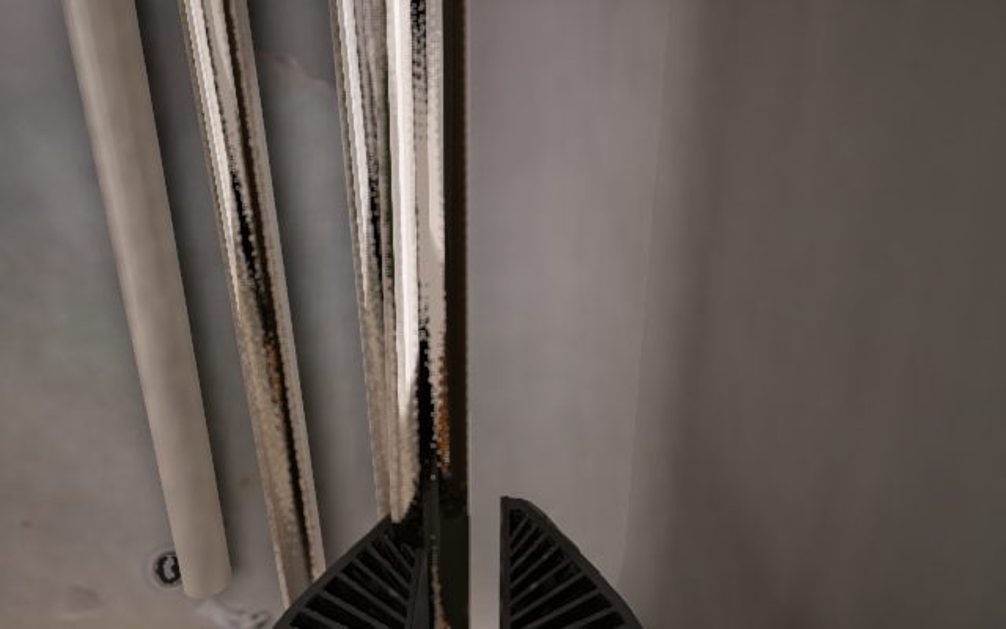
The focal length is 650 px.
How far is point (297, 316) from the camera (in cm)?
20.0
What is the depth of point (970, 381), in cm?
7.7
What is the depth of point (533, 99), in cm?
17.4
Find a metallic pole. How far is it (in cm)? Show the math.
Location: (440, 225)
Edge pixels: (383, 314), (469, 314)
Apparent span = 469 - 383 = 86 px
Actual span ≈ 1.5 cm
Distance = focal length × actual span / apparent span = 650 × 1.5 / 86 = 11.3 cm
